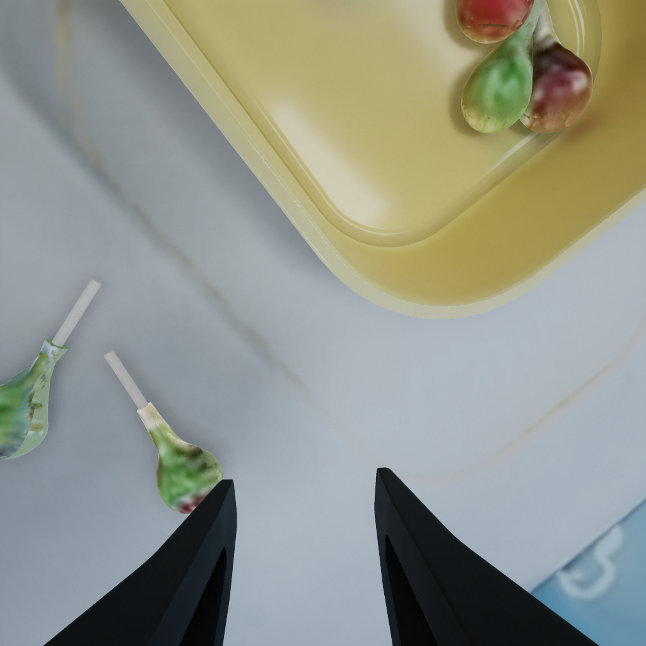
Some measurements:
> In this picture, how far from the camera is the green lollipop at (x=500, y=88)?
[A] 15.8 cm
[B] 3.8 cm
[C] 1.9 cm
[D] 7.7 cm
[A] 15.8 cm
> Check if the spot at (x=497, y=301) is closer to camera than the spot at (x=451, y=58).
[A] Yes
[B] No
[A] Yes
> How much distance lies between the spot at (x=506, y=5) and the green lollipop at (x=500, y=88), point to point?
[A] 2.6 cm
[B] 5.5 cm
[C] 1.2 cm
[A] 2.6 cm
